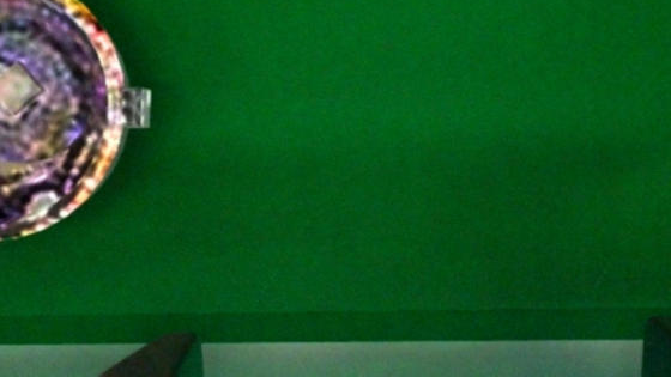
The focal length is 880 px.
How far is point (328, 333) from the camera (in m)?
0.133
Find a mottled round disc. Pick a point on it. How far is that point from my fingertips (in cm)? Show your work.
Where the fingertips would meet: at (423, 365), depth: about 10.8 cm
Mottled round disc: at (24, 81), depth: about 12.7 cm
Forward = object depth - fingertip depth = 12.7 - 10.8 = 1.9 cm
Right of the fingertips: about -5.6 cm
Down from the fingertips: about -3.5 cm
Straight-line distance = sqrt(forward^2 + right^2 + down^2) = sqrt(1.9^2 + (-5.6)^2 + (-3.5)^2) = 6.9 cm
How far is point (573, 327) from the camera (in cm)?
13.3
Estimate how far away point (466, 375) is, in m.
0.133
